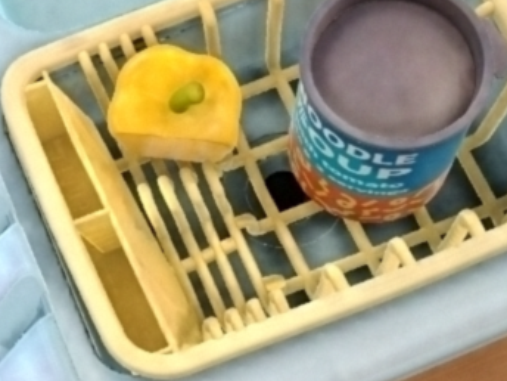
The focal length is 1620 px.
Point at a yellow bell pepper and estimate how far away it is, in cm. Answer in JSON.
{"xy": [167, 102], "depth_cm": 56.8}
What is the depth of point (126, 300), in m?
0.594
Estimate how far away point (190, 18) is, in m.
0.598
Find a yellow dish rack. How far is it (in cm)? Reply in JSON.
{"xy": [90, 204], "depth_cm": 60.9}
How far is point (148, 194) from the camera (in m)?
0.579
